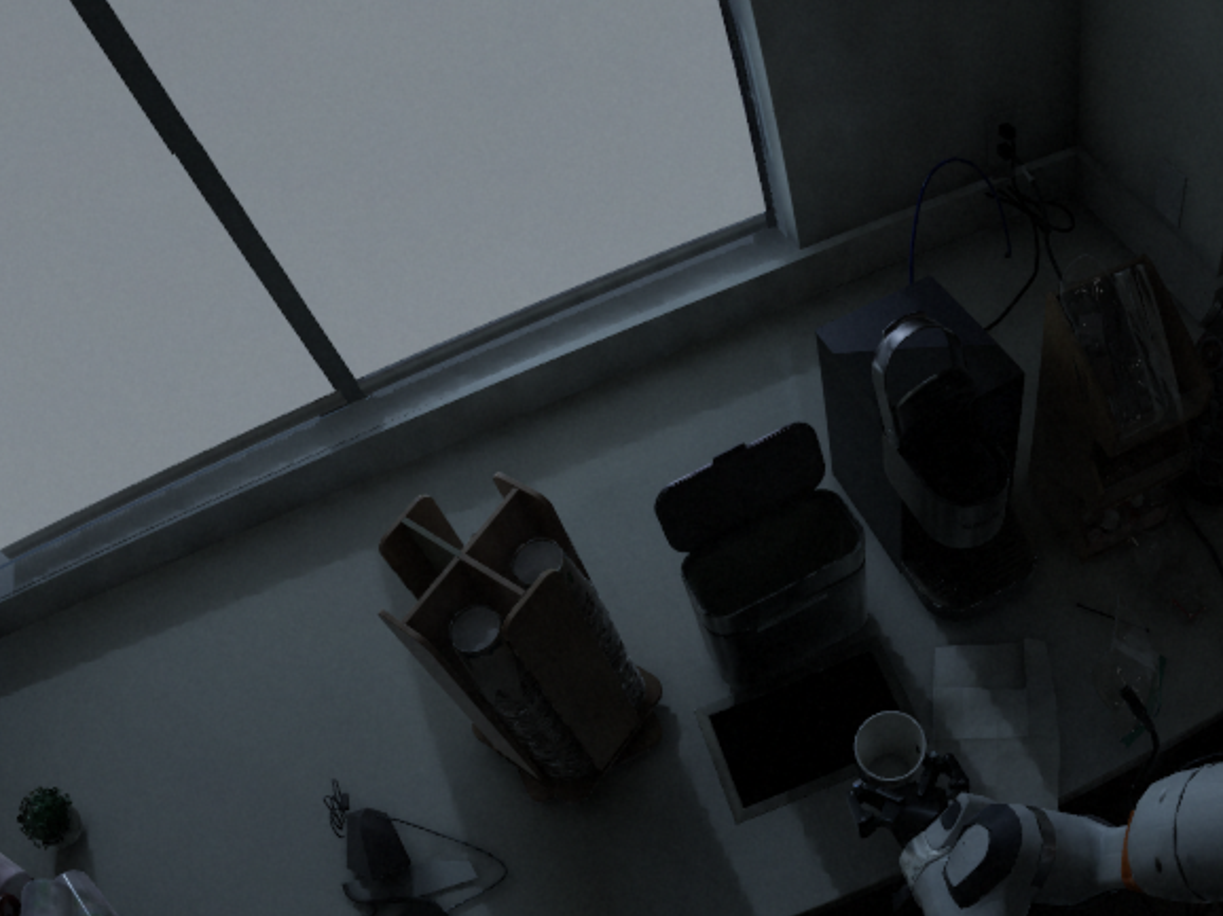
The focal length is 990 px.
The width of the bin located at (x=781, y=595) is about 0.25 m.
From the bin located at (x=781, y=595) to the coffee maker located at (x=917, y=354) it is 0.37 m.
